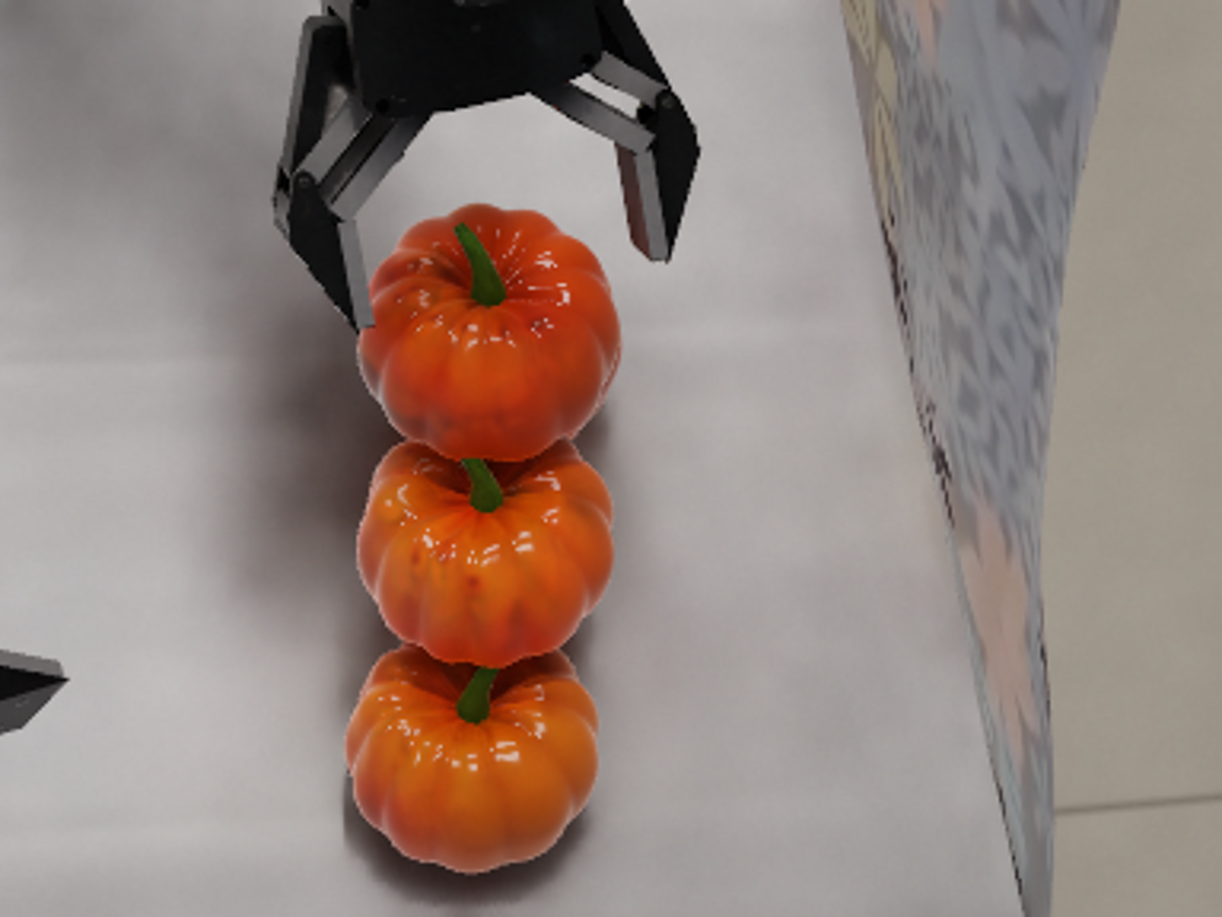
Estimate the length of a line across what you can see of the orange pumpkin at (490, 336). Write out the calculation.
Real size: about 8.4 cm
Edge pixels: (467, 458), (514, 210)
Apparent size = sqrt((514 - 467)^2 + (458 - 210)^2) = 252 px
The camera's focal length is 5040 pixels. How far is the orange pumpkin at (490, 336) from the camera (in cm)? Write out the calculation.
Distance from the camera = focal length * real size / apparent size = 5040 * 8.4 / 252 = 168.0 cm
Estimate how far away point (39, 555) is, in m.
1.802
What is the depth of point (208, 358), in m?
1.855
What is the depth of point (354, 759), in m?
1.714
